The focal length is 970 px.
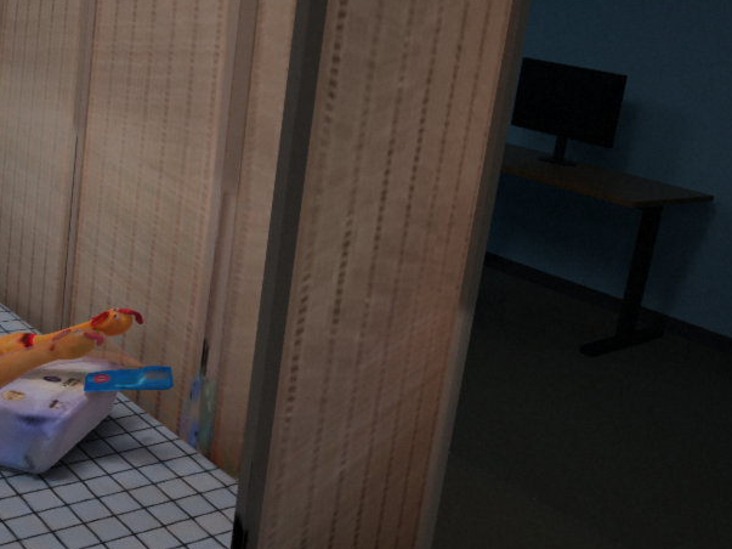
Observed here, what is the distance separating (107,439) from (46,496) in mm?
169

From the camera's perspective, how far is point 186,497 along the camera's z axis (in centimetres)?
121.8

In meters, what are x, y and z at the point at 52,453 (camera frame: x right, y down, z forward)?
(-0.388, 0.222, 1.213)

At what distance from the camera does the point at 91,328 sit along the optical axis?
1.360 metres

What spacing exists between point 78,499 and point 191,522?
0.141 m

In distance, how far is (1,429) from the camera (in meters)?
1.218

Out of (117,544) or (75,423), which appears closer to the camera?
(117,544)

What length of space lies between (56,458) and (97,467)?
5.7 centimetres

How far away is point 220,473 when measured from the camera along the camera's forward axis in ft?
4.231

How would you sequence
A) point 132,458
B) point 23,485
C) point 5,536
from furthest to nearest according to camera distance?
point 132,458 → point 23,485 → point 5,536

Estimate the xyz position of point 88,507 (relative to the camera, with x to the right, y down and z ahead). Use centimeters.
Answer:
(-33.1, 27.7, 116.5)

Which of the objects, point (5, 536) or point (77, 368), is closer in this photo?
point (5, 536)

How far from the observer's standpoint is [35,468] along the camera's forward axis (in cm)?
120.9

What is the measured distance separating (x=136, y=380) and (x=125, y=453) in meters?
0.101

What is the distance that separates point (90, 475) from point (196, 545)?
20.3 centimetres

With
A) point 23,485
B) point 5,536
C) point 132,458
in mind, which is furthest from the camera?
point 132,458

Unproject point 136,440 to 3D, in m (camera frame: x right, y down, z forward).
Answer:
(-0.316, 0.228, 1.345)

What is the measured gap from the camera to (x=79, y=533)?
1109 millimetres

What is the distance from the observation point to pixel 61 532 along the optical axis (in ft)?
3.629

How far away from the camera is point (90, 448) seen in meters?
1.304

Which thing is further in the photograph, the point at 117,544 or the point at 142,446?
the point at 142,446

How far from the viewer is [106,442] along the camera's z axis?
1326mm

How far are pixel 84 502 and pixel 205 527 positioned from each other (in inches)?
5.96
